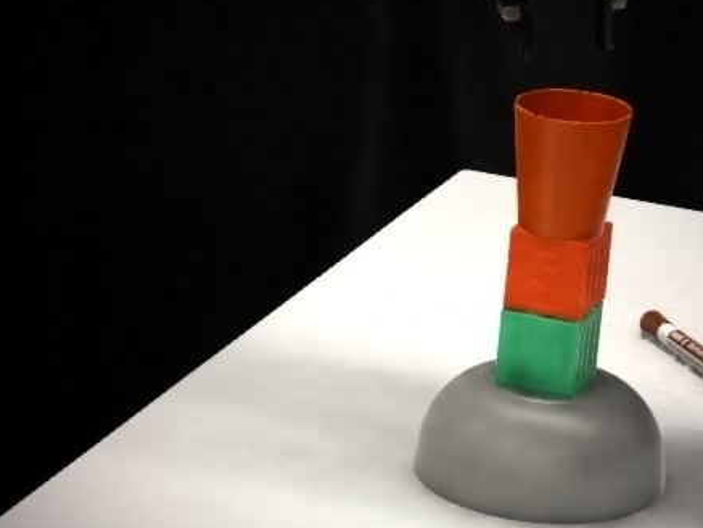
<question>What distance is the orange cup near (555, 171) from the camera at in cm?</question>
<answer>192 cm</answer>
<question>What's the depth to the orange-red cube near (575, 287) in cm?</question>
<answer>195 cm</answer>
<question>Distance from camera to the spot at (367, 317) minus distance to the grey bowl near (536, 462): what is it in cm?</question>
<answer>36 cm</answer>
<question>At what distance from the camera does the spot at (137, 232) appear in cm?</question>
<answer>307 cm</answer>
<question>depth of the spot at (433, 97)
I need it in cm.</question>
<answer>294 cm</answer>
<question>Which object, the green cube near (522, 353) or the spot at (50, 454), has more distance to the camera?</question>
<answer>the spot at (50, 454)</answer>
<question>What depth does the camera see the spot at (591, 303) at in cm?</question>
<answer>197 cm</answer>
